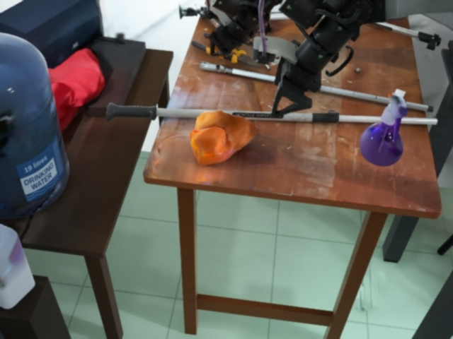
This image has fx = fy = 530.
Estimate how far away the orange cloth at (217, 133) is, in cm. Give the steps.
Real span ≈ 12.9 cm
Edges: (193, 152), (240, 116)
Apparent span = √((240 − 193)² + (152 − 116)²) = 59 px
Depth = focal length × real span ÷ apparent span = 530 × 12.9 ÷ 59 = 115.9 cm
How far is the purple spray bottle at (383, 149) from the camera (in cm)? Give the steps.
Real span ≈ 9.4 cm
Edges: (371, 125), (391, 165)
Apparent span = √((391 − 371)² + (165 − 125)²) = 45 px
Depth = focal length × real span ÷ apparent span = 530 × 9.4 ÷ 45 = 110.7 cm
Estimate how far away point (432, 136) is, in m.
1.504
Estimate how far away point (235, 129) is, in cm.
111.8
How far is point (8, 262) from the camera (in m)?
1.222
